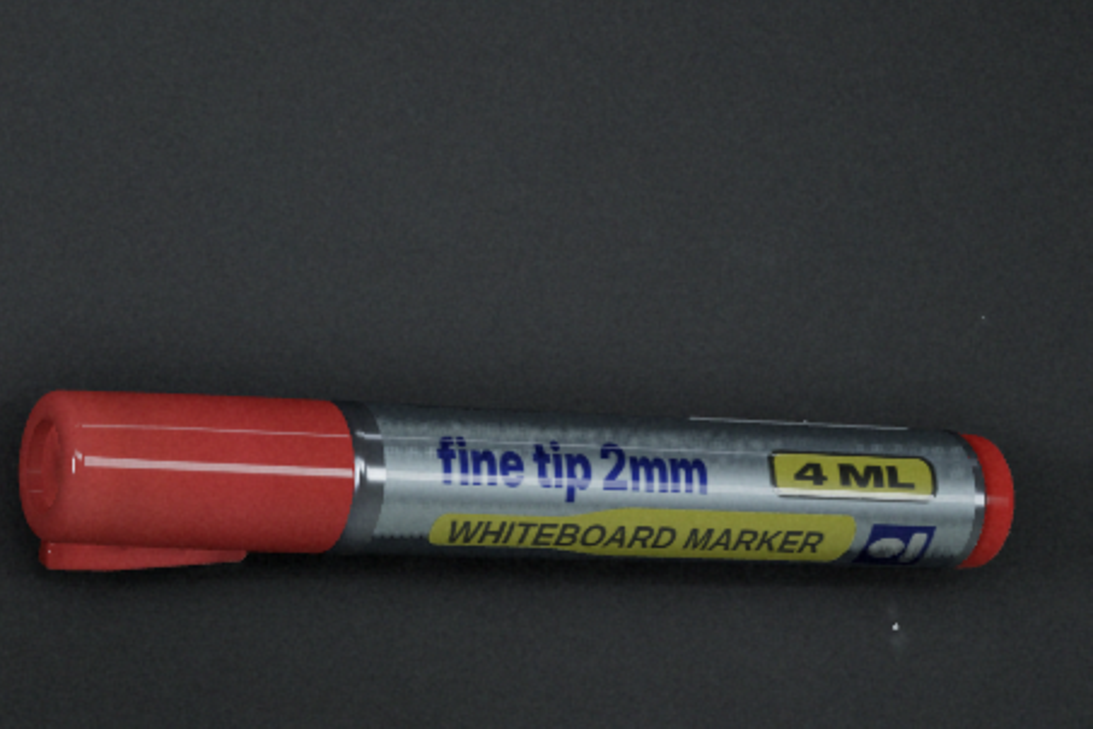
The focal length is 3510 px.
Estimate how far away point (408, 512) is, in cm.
40.2
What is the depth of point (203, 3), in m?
0.41
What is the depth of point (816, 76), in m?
0.46
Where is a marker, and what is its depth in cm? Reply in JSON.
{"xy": [816, 486], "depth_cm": 42.7}
